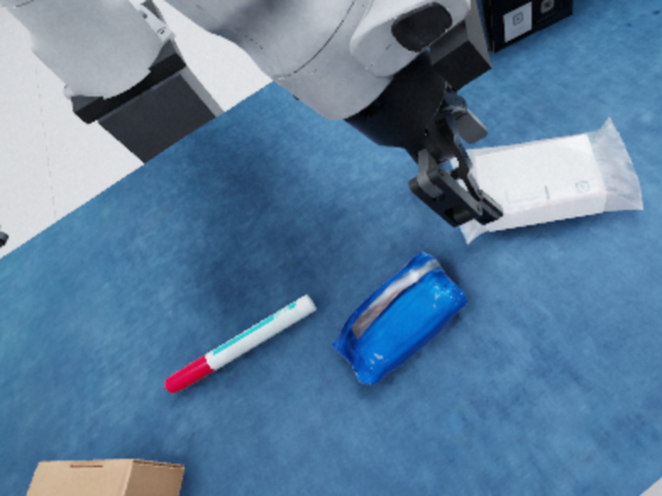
The distance between the lens and the blue packet at (410, 329) is 37.0 cm.
Checking pixel (639, 141) against pixel (420, 178), the farther from the camera turns out to be pixel (639, 141).
The camera sees pixel (427, 109) at a depth of 30.2 cm.
The blue packet at (410, 329) and pixel (432, 205) sit about 10.6 cm from each other.
